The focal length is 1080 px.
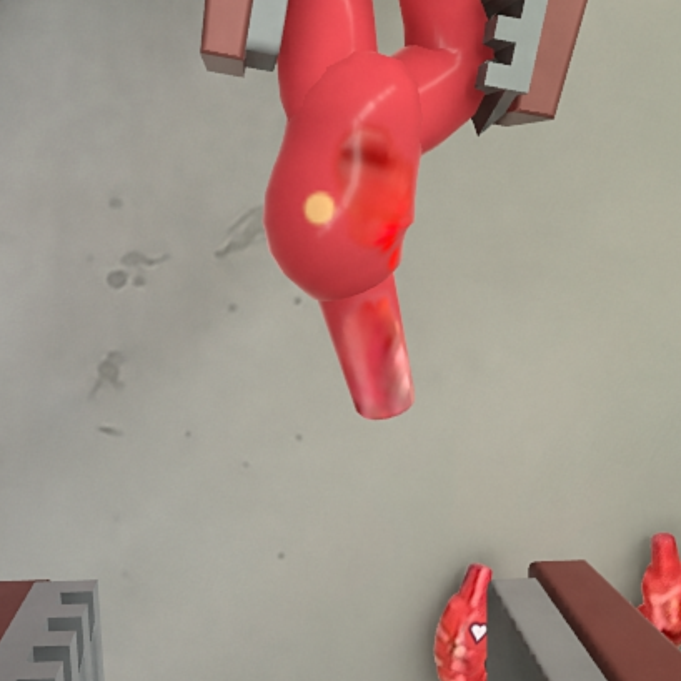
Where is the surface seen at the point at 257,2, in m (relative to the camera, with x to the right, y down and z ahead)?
(-0.007, -0.030, 0.095)

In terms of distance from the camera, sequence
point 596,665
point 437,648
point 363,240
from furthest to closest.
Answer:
point 437,648 → point 363,240 → point 596,665

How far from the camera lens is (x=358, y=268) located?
98 mm

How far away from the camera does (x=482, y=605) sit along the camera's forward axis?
0.28 m

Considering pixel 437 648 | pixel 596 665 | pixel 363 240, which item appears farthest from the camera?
pixel 437 648

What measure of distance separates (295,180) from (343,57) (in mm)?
12

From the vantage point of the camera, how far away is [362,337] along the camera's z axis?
0.10 m

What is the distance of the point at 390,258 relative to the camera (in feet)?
0.33

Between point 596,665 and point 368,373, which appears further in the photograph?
point 368,373

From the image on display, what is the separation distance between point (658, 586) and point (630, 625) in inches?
9.84

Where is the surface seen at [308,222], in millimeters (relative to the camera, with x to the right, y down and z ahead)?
(-3, -10, 96)

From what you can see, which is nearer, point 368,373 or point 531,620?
point 531,620

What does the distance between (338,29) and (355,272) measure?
0.071ft

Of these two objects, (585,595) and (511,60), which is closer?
(585,595)

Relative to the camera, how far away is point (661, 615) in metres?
0.29

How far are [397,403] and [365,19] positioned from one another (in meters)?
0.04

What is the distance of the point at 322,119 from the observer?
0.314ft

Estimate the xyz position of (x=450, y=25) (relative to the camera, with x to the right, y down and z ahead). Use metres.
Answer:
(0.010, -0.029, 0.100)

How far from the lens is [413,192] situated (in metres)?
0.10

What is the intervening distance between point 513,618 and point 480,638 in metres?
0.23

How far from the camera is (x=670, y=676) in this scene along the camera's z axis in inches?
2.11

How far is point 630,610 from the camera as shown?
0.06 metres

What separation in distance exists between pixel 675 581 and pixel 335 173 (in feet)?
0.76
